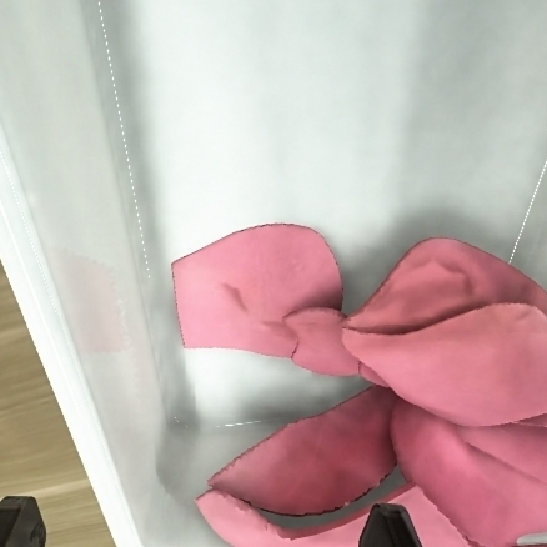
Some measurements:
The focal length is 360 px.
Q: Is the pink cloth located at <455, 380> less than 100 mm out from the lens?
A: No.
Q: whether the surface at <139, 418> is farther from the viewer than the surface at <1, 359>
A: No.
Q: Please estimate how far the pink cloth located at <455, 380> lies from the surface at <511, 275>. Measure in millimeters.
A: About 62 mm.
